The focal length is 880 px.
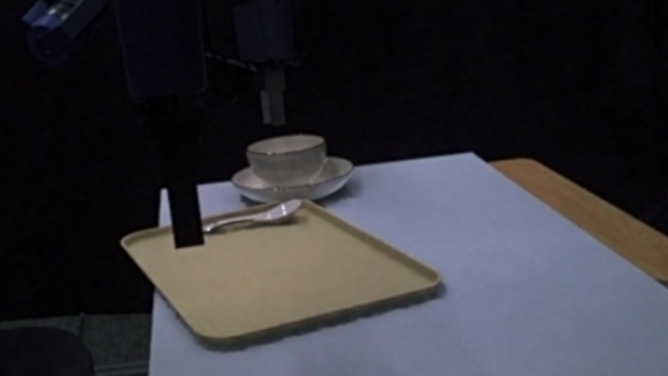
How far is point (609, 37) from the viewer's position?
232.4 centimetres

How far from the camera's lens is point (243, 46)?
52.49 inches

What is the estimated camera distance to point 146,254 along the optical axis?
42.33 inches

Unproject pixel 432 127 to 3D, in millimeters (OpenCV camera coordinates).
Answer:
(261, -162, 2399)

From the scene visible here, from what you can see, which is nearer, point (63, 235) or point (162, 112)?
point (162, 112)

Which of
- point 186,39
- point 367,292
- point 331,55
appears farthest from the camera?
point 331,55

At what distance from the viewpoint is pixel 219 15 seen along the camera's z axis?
2.222 meters

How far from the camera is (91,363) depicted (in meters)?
1.217

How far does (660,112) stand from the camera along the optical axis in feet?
8.034

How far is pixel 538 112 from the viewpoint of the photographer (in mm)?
2365

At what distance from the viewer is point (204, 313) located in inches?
34.93

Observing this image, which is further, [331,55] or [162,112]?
[331,55]

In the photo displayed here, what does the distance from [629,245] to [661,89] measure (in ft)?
4.955

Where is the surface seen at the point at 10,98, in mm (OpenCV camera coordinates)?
(-864, -241, 2288)

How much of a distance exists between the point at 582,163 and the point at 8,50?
5.044ft

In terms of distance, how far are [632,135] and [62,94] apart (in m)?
1.491

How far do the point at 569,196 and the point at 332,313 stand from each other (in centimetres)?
53.3
